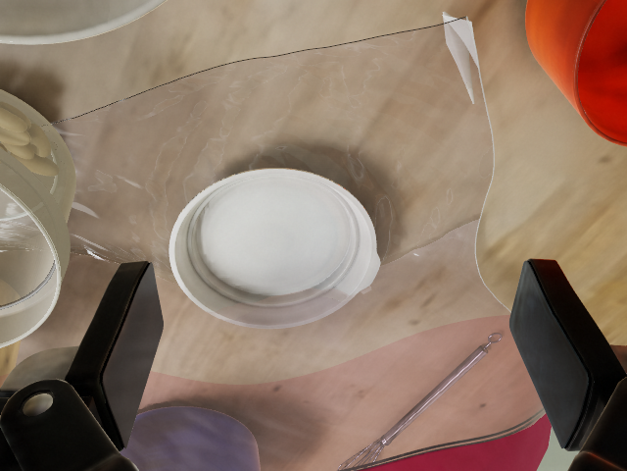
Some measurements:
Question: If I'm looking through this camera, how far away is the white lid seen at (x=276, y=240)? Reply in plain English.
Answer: The white lid seen at (x=276, y=240) has a depth from the camera of 10.9 inches.

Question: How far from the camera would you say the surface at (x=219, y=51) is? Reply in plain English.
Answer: In this image, the depth of the surface at (x=219, y=51) is roughly 8.8 inches.

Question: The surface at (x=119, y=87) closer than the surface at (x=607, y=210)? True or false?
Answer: true

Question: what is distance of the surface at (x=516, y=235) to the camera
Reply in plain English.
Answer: The camera sees the surface at (x=516, y=235) at a depth of 11.6 inches.

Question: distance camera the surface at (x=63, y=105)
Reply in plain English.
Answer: The camera's distance to the surface at (x=63, y=105) comes out to 9.0 inches.

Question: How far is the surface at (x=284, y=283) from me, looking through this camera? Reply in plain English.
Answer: The camera sees the surface at (x=284, y=283) at a depth of 11.6 inches.

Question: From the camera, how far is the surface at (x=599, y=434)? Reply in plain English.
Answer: From the viewpoint of this photo, the surface at (x=599, y=434) is 3.4 inches away.

